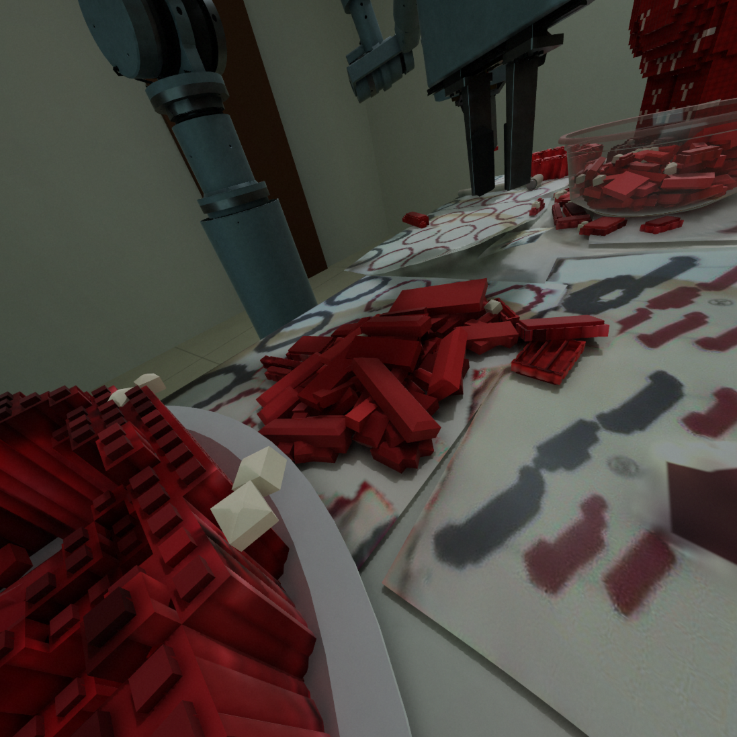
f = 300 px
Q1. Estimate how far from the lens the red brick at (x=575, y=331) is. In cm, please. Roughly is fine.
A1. ~16 centimeters.

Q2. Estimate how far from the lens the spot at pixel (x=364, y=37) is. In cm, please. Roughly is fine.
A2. ~67 centimeters.

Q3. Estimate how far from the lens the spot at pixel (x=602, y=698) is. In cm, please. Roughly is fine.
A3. ~6 centimeters.

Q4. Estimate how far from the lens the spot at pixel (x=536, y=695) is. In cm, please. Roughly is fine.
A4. ~7 centimeters.

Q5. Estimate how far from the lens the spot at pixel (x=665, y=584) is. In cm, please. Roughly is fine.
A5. ~8 centimeters.

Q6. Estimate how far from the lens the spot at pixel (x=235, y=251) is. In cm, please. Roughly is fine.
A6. ~60 centimeters.

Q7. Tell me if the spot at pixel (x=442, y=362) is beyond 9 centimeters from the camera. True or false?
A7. True.

